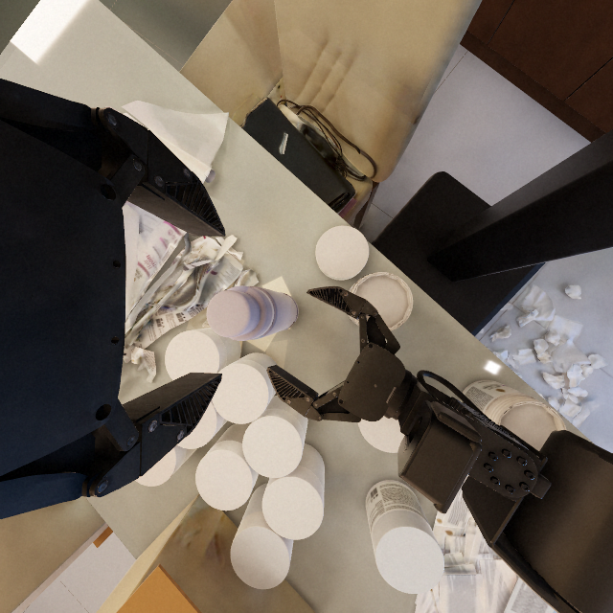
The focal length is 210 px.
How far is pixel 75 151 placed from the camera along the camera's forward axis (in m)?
0.075

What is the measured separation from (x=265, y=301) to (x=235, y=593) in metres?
0.513

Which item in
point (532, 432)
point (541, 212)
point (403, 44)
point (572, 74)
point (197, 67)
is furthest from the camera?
point (572, 74)

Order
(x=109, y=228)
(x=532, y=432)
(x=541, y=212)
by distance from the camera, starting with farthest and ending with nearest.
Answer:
(x=541, y=212) > (x=532, y=432) > (x=109, y=228)

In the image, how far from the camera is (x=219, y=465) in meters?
0.353

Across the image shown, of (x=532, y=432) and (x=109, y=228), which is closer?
(x=109, y=228)

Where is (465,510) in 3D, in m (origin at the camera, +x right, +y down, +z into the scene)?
(0.298, 0.382, 0.393)

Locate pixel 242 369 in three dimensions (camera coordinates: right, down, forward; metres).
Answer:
(-0.106, 0.105, 0.351)

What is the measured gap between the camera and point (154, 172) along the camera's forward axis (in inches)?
3.82

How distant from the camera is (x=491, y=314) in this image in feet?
2.765

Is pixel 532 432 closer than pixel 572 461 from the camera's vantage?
No

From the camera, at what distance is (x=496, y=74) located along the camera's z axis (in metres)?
1.101

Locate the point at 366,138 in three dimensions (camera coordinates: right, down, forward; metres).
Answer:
(0.164, -0.460, 0.575)

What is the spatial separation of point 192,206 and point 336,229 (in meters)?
0.317

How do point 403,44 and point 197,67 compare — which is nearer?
point 403,44

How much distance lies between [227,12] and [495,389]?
138.8cm

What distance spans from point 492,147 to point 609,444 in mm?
1590

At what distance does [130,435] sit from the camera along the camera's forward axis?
0.288ft

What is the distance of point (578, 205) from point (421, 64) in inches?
14.70

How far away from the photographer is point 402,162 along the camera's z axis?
114.4cm

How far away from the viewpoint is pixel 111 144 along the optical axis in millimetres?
85

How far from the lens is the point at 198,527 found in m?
0.391

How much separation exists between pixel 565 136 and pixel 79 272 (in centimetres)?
190.2
